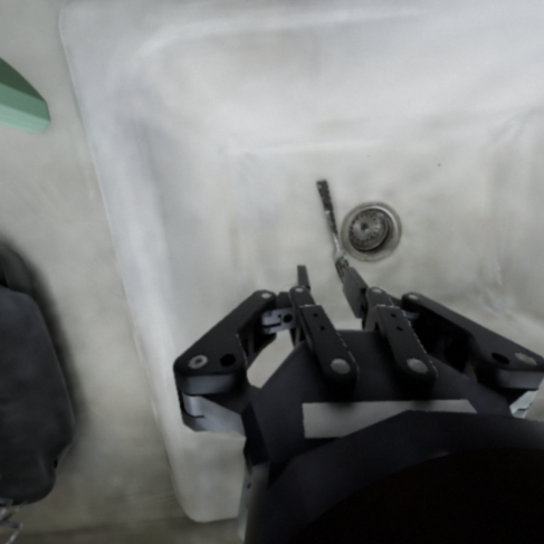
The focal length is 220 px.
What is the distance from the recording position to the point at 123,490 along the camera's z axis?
1.097 feet

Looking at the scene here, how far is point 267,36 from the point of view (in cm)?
15.6

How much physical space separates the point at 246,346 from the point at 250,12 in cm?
23.3

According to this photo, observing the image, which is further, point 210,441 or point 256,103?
point 210,441

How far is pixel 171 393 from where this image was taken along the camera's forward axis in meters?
0.26

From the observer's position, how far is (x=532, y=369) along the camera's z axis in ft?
0.21

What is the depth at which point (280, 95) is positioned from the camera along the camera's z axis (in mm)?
227

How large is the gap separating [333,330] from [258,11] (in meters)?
0.23

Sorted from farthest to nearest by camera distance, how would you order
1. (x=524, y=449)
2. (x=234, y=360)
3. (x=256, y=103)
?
1. (x=256, y=103)
2. (x=234, y=360)
3. (x=524, y=449)

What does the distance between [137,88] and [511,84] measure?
413 mm

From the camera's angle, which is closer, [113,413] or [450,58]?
[450,58]

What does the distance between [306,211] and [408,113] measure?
0.695 ft

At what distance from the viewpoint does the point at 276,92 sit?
0.727 feet

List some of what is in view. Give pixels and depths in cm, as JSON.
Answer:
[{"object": "green faceted bar", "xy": [10, 101], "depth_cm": 17.8}, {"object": "sink strainer", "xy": [366, 230], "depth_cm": 39.0}, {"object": "fork", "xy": [337, 256], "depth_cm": 38.9}]

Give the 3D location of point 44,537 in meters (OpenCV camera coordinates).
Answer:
(-0.285, 0.340, 0.371)

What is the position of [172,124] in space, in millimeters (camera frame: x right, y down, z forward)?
(-97, -158, 227)

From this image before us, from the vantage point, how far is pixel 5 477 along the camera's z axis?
0.31 m

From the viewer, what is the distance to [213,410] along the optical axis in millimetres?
78
